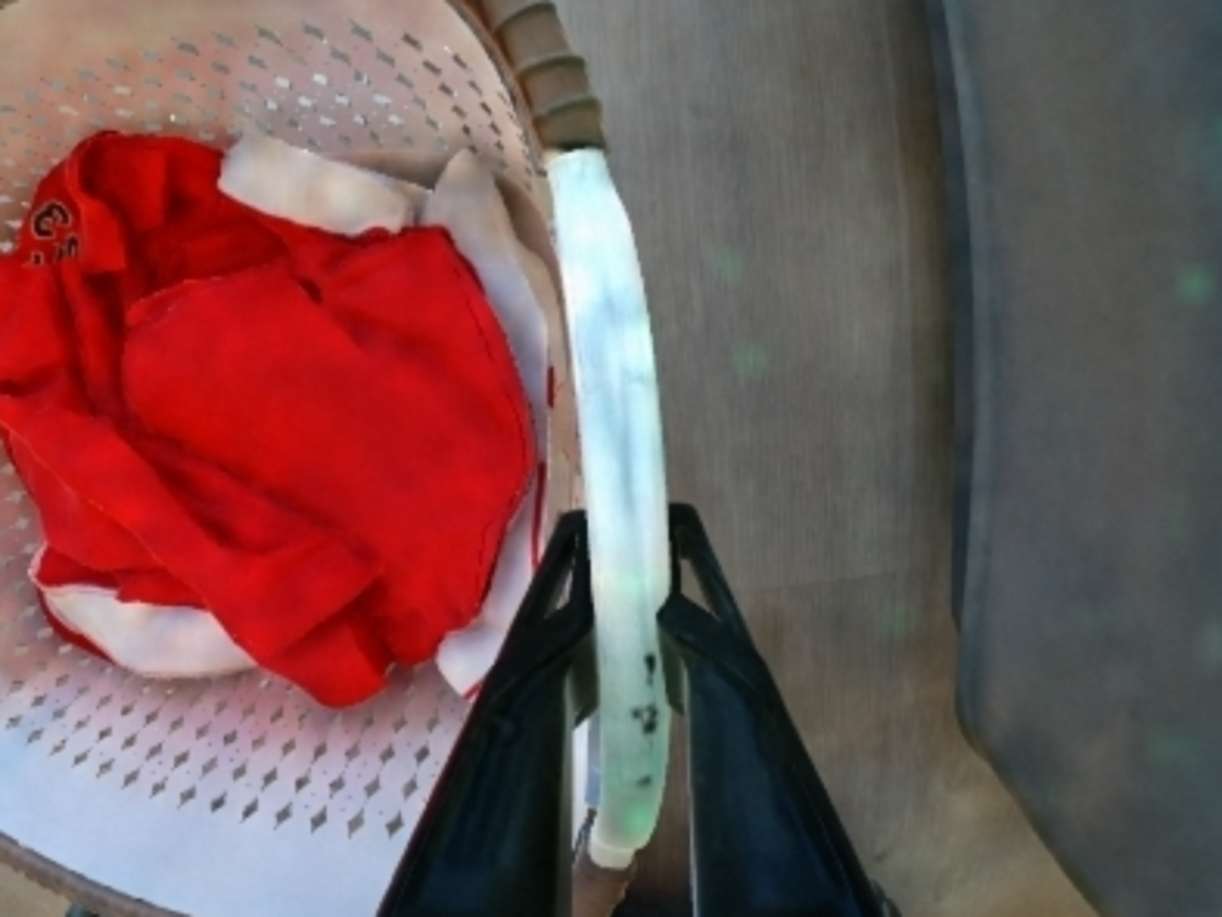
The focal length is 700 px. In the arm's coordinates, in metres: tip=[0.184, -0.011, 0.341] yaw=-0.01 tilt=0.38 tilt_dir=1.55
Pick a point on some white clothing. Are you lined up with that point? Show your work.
White clothing: pixel (352, 191)
Spot straight below the gripper: (632, 347)
Offset right in the image ≈ -0.080 m
Offset up in the image ≈ 0.064 m
Image right, in the arm's axes = (cos(yaw), sin(yaw)) = (cos(-0.01), sin(-0.01)) = (1.000, -0.010)
Image up, in the arm's axes = (-sin(yaw), cos(yaw)) = (0.010, 1.000)
Move = offset right × image right + offset up × image up = -0.080 × (1.000, -0.010) + 0.064 × (0.010, 1.000) = (-0.079, 0.065) m
Goal = tip + move = (0.184, -0.011) + (-0.079, 0.065) = (0.105, 0.054) m
Distance to move = √((-0.079)² + 0.065²) = 0.102 m
Lined up (within 0.02 m)? 0.102 ≥ 0.02, so no
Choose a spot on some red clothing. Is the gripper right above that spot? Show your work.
Red clothing: pixel (278, 439)
Spot straight below the gripper: (632, 347)
Offset right in the image ≈ -0.108 m
Offset up in the image ≈ -0.009 m
Image right, in the arm's axes = (cos(yaw), sin(yaw)) = (cos(-0.01), sin(-0.01)) = (1.000, -0.010)
Image up, in the arm's axes = (-sin(yaw), cos(yaw)) = (0.010, 1.000)
Move = offset right × image right + offset up × image up = -0.108 × (1.000, -0.010) + (-0.009) × (0.010, 1.000) = (-0.108, -0.008) m
Goal = tip + move = (0.184, -0.011) + (-0.108, -0.008) = (0.076, -0.019) m
Distance to move = √((-0.108)² + (-0.008)²) = 0.108 m
Lined up (within 0.02 m)? 0.108 ≥ 0.02, so no
